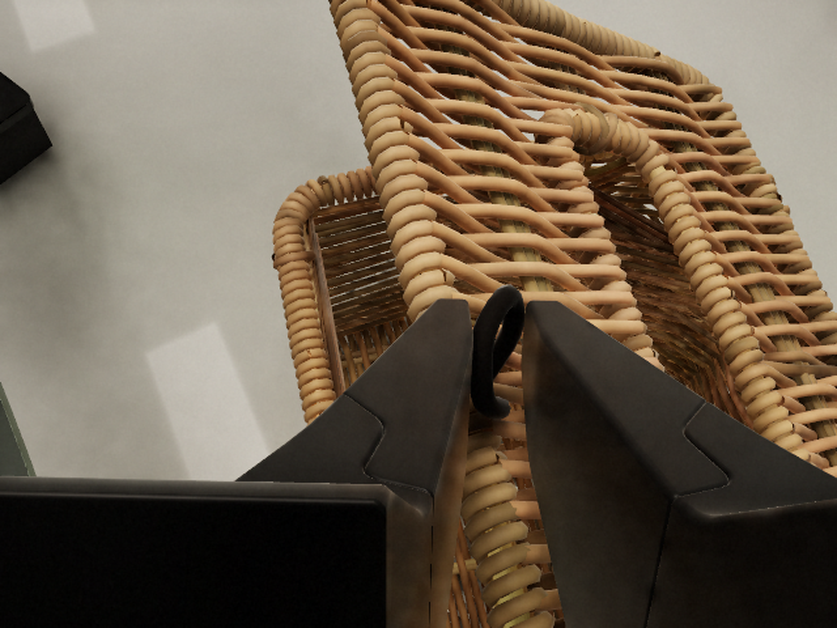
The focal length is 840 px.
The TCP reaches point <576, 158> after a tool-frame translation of 2.2 centimetres to the right, 0.3 centimetres up and 6.8 centimetres forward.
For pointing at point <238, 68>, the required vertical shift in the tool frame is down.
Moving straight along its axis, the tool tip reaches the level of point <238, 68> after 27.3 centimetres.
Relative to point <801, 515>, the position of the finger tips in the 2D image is higher.
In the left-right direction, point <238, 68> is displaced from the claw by 9.1 centimetres to the left.
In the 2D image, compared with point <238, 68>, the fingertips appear lower.
